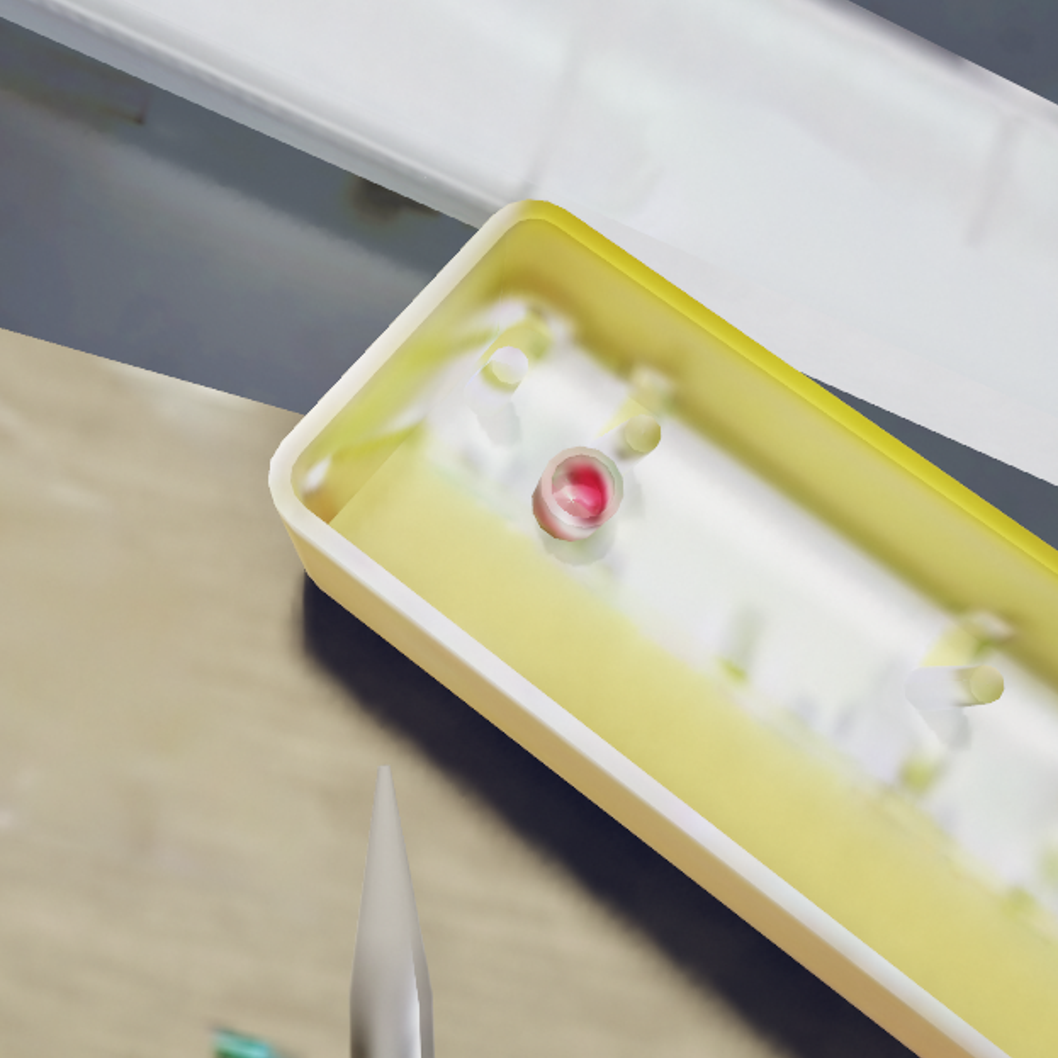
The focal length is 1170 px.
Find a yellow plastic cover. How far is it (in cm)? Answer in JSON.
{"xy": [967, 724], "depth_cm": 16.8}
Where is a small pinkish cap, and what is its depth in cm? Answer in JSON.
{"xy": [579, 489], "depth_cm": 16.5}
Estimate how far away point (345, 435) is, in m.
0.147
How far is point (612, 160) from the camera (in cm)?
19.5
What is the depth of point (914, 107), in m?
0.196
